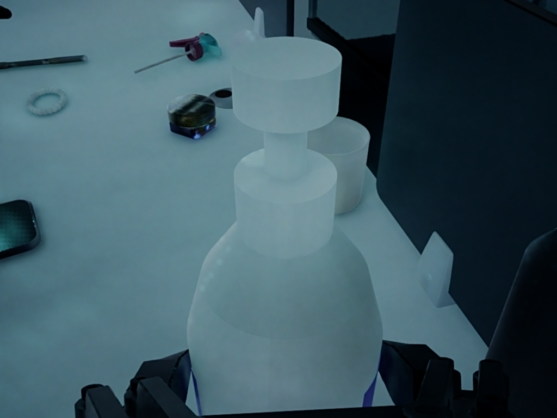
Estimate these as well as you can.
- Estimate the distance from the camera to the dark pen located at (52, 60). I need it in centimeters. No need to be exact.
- Roughly 88 cm.
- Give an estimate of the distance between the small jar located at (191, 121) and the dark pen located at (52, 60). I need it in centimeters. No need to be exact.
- Roughly 36 cm.
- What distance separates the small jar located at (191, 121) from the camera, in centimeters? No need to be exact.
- Roughly 67 cm.
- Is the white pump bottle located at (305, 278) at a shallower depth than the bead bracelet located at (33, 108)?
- Yes.
